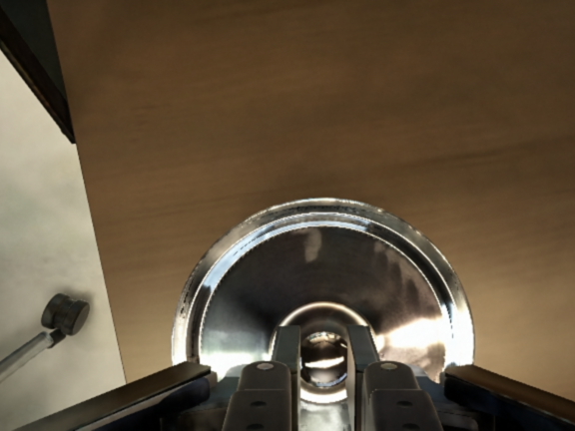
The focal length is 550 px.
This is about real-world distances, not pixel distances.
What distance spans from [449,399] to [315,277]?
6.4cm

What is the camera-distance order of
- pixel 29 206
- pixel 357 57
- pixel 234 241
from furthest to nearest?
pixel 29 206, pixel 357 57, pixel 234 241

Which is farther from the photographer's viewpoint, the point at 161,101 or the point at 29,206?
the point at 29,206

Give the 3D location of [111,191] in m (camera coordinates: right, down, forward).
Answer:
(-0.077, -0.011, 0.245)

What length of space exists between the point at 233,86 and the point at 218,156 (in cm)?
3.1

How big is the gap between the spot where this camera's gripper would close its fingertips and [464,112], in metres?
0.126

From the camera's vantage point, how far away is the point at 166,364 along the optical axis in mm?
251

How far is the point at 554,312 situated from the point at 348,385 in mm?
131

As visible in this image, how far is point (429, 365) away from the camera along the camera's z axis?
0.590 feet

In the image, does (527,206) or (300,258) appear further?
(527,206)

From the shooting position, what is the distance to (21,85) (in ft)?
3.106

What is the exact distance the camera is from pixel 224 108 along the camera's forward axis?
0.239m

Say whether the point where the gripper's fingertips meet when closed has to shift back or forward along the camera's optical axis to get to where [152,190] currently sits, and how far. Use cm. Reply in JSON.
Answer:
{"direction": "forward", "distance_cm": 6.6}

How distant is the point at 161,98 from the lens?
24.0cm

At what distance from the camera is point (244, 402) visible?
10.4 centimetres

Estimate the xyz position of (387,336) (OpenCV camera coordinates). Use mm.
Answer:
(32, 39, 177)

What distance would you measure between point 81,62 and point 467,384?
203 mm

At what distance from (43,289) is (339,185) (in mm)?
882

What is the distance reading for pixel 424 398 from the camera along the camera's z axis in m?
0.104

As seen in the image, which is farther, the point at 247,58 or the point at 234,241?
the point at 247,58

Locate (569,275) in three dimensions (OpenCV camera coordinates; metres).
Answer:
(0.126, 0.027, 0.241)

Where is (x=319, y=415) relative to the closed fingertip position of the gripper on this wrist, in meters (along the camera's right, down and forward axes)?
(-0.001, 0.020, 0.003)

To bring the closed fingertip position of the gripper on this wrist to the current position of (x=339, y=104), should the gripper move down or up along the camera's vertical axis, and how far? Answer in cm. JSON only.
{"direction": "up", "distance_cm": 9.4}

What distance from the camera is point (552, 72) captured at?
23.3 centimetres

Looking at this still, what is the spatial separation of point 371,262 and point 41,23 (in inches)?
7.87

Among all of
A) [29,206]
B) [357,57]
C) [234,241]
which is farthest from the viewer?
[29,206]

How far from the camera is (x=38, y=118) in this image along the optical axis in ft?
3.123
